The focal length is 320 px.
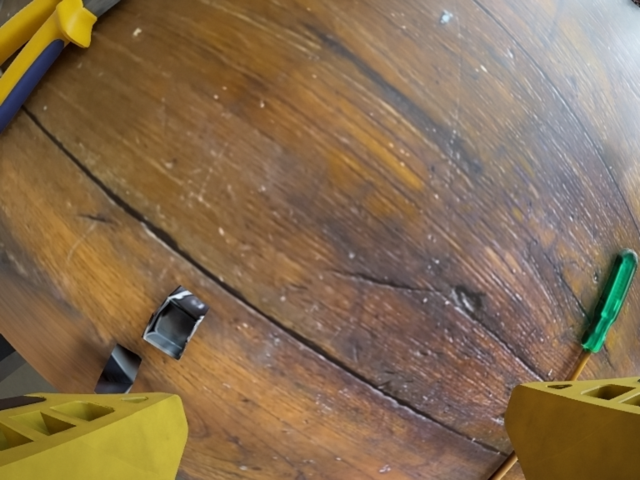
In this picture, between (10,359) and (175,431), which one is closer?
(175,431)

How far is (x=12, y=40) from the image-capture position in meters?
0.092

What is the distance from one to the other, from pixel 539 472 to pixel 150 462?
0.300 ft

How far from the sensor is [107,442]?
0.134 ft

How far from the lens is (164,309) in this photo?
0.434 feet

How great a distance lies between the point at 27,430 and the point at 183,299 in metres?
0.095

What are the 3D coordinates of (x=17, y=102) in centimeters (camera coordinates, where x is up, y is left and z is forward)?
(6.9, 15.1, 10.1)

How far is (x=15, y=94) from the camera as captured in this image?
0.317 feet

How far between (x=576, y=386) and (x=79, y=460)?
0.338ft

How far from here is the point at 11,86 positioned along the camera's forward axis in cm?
9.3

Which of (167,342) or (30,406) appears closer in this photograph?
(30,406)

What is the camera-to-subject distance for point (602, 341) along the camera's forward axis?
5.79 inches

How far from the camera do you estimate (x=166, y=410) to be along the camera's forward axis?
0.209ft

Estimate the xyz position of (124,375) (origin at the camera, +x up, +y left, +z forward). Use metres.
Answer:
(-0.060, 0.087, 0.118)

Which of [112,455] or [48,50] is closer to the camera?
[112,455]

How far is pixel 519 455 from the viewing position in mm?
62

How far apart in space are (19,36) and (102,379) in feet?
0.585
